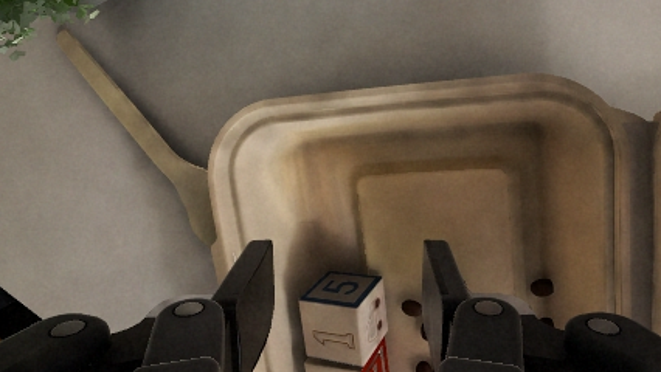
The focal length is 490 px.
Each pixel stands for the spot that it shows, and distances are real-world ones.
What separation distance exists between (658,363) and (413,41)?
16.4cm

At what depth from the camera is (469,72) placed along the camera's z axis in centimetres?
20.3

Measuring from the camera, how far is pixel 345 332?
0.713 ft

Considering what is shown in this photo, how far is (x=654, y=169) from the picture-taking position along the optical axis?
149 mm

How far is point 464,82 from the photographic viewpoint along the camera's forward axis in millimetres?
162

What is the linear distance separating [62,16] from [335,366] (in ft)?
0.583

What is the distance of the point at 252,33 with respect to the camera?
0.231 m

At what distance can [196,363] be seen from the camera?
7.0cm

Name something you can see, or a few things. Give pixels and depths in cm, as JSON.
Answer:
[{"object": "spoon", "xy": [168, 163], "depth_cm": 25.4}, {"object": "wooden block", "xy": [352, 323], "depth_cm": 21.4}]

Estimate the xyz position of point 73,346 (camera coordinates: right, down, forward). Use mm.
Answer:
(-41, 26, 83)

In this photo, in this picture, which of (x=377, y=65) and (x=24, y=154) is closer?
(x=377, y=65)

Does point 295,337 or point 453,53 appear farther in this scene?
point 295,337

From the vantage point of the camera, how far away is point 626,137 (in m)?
0.151

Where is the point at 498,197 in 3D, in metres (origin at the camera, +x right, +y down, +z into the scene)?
(0.073, 0.005, 0.207)

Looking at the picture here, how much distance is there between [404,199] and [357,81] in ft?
0.188

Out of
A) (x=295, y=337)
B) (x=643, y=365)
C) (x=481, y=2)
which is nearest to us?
(x=643, y=365)

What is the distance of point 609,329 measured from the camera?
79 millimetres

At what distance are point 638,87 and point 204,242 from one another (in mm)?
213
